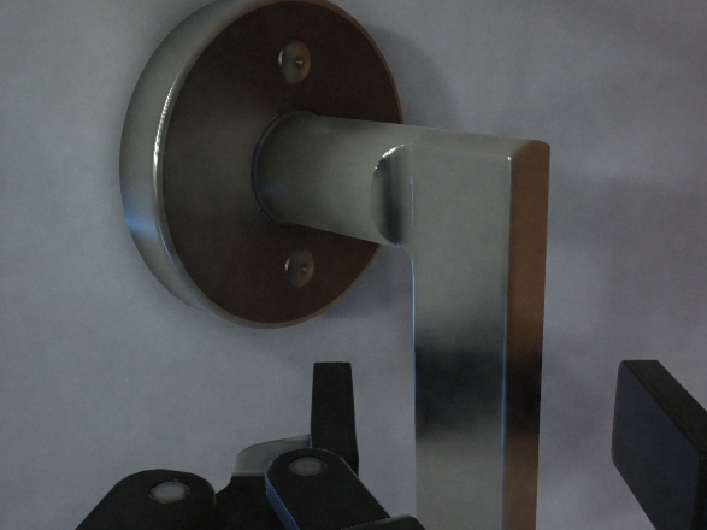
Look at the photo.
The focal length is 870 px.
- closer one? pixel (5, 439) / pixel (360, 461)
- Pixel (5, 439) is nearer the lens.
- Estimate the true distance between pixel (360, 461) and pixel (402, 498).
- Approximately 24 millimeters.
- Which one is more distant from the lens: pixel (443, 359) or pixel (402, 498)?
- Pixel (402, 498) is more distant.
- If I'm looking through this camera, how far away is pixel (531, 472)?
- Around 154 millimeters.
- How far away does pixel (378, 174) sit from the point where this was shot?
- Around 146 millimeters.
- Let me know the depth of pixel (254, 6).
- Looks like 158 millimeters.
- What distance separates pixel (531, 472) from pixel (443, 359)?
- That's roughly 26 millimeters.
